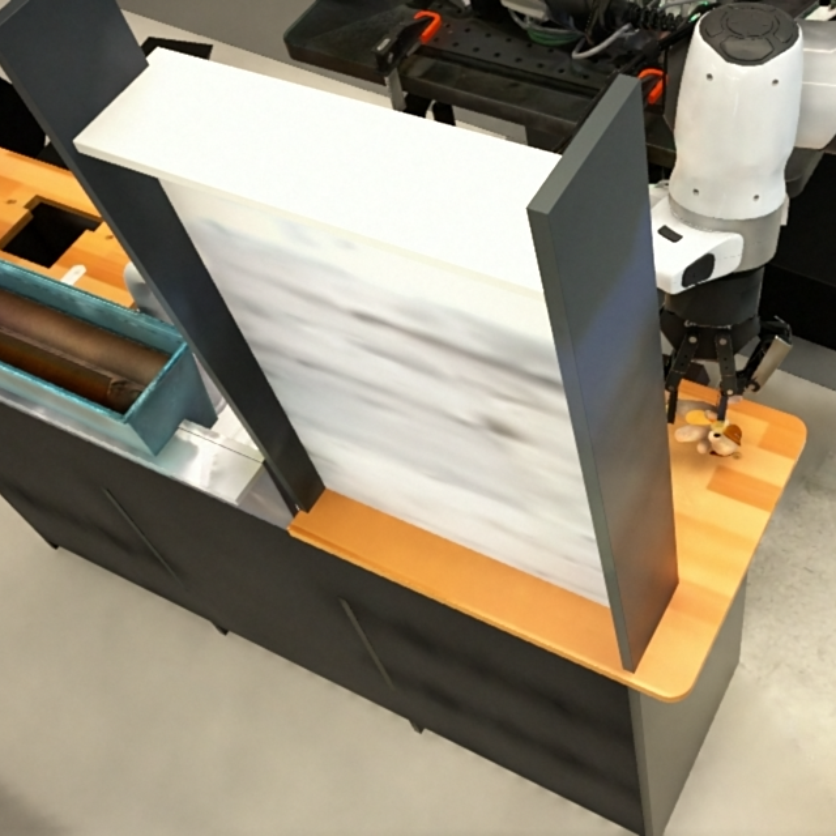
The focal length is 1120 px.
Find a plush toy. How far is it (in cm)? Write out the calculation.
Position in the image: (707, 433)
Endpoints: (685, 425), (741, 433)
Span in pixels = √((741 - 685)² + (433 - 425)²) = 57 px
Real span ≈ 5.0 cm
Distance from the camera = focal length · real span / span in pixels = 1120 · 5.0 / 57 = 98.2 cm
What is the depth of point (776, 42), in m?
0.761
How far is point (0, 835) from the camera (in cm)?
151.1
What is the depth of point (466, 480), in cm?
88.4
